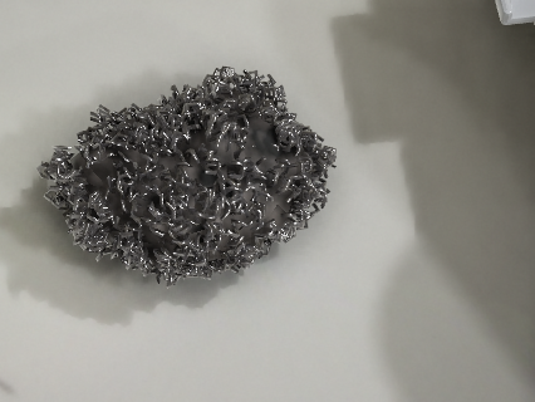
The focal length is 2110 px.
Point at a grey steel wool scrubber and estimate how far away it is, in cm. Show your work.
Location: (239, 152)
Edges: (65, 221), (323, 140)
Apparent span = √((323 − 65)² + (221 − 140)²) = 270 px
Real span ≈ 6.3 cm
Depth = focal length × real span ÷ apparent span = 2110 × 6.3 ÷ 270 = 49.2 cm
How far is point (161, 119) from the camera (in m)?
0.495
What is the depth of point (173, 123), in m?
0.494
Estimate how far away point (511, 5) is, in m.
0.491
